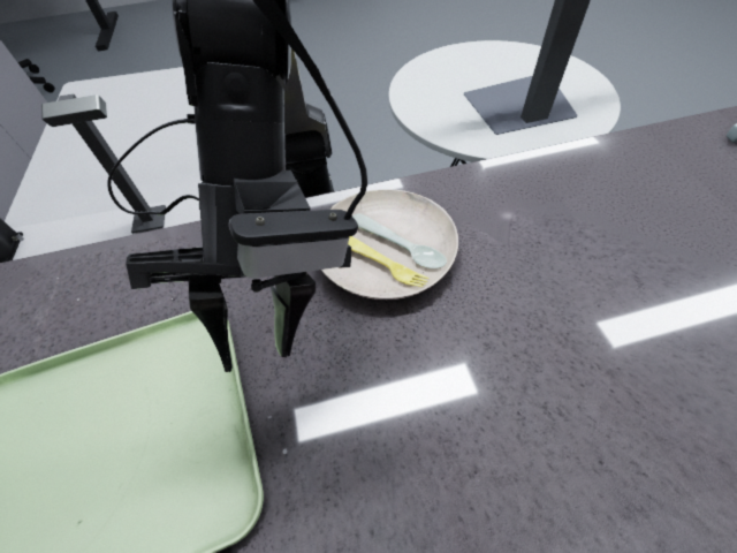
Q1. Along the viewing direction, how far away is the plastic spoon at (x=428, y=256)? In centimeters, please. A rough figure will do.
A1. 53 centimetres

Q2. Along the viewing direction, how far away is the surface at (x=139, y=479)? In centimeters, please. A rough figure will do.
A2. 39 centimetres

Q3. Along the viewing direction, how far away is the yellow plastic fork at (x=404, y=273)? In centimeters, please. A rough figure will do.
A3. 52 centimetres

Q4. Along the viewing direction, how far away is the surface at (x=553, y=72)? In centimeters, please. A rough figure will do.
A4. 85 centimetres

